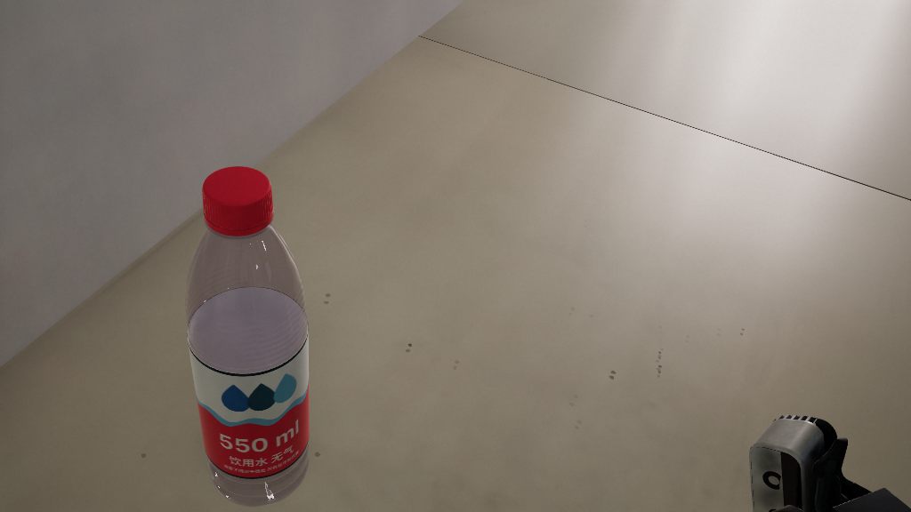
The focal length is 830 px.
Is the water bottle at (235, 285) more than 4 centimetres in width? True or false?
True.
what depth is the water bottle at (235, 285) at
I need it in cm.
39.1
